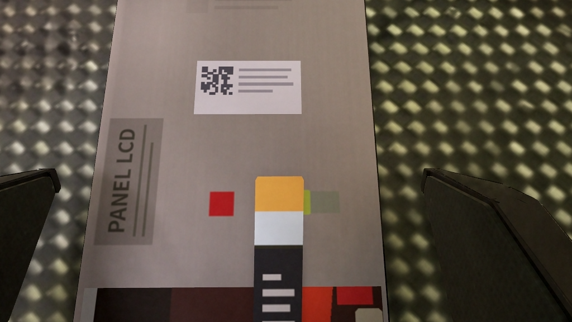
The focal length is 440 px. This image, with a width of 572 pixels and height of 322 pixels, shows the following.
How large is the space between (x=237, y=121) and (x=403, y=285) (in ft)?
0.19

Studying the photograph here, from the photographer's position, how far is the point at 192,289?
0.10m

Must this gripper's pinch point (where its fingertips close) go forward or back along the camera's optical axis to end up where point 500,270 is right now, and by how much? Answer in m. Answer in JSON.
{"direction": "back", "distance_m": 0.035}

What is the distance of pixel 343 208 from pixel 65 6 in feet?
0.33

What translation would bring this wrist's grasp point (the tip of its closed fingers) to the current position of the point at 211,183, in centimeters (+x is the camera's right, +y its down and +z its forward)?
(-0.8, 0.2, 1.0)

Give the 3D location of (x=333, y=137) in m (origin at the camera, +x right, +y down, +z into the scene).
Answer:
(0.012, -0.006, 0.115)

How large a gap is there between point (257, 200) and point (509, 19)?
0.09 metres

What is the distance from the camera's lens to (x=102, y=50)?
125mm

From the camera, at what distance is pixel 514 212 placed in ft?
0.22

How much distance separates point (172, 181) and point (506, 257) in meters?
0.08

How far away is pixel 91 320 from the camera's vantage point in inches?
3.92

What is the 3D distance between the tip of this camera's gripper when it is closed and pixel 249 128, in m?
0.02

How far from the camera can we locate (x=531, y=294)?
57 mm

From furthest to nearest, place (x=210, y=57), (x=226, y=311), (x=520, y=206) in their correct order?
(x=210, y=57)
(x=226, y=311)
(x=520, y=206)

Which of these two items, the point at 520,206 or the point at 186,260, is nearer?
the point at 520,206

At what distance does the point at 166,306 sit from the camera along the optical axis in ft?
0.33

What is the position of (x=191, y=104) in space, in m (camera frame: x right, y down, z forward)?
(-0.025, -0.015, 0.117)

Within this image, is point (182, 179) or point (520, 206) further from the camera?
point (182, 179)

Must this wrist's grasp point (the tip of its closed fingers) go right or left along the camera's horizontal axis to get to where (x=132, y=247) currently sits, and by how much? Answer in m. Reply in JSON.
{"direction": "left", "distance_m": 0.026}

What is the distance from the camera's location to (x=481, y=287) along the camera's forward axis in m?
0.07

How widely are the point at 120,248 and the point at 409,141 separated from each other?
0.254 ft

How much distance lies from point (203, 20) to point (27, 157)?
2.34 inches

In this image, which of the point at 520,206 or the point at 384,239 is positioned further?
the point at 384,239

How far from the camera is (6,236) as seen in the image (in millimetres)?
82

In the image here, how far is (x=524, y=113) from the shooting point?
0.12 meters

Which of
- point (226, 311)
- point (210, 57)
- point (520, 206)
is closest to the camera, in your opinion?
point (520, 206)

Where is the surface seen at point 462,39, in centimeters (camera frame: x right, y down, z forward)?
(5.1, -3.5, 12.7)
